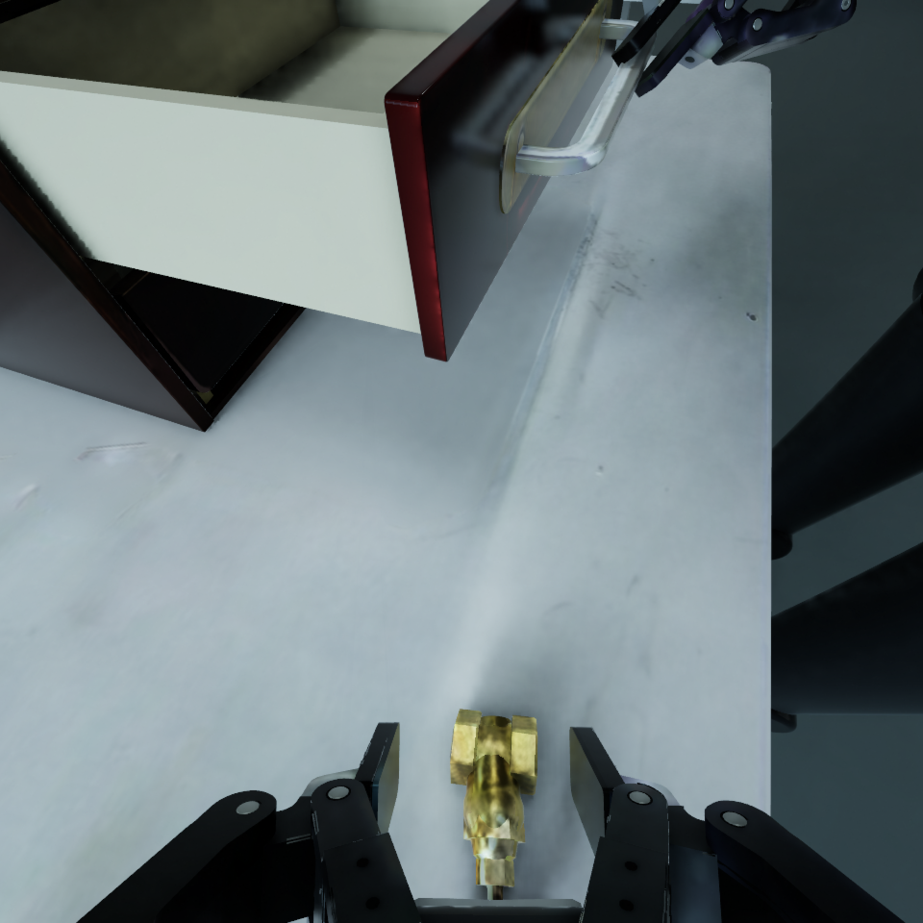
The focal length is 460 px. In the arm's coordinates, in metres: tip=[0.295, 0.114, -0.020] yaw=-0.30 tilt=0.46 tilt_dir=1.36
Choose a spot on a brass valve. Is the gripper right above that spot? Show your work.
Brass valve: pixel (509, 761)
Where the gripper would land: (483, 753)
Error right in the picture ≈ 0.009 m
Error up in the picture ≈ -0.003 m
Picture right, in the arm's axes = (cos(yaw), sin(yaw)) = (cos(-0.30), sin(-0.30)) = (0.955, -0.296)
Picture up, in the arm's axes = (-sin(yaw), cos(yaw)) = (0.296, 0.955)
Move = error right × picture right + error up × picture up = 0.009 × (0.955, -0.296) + (-0.003) × (0.296, 0.955) = (0.008, -0.006) m
Target = tip + move = (0.295, 0.114) + (0.008, -0.006) = (0.303, 0.108) m
Length of the move = √(0.008² + (-0.006)²) = 0.010 m
Lined up (within 0.02 m)? 0.010 < 0.02, so yes
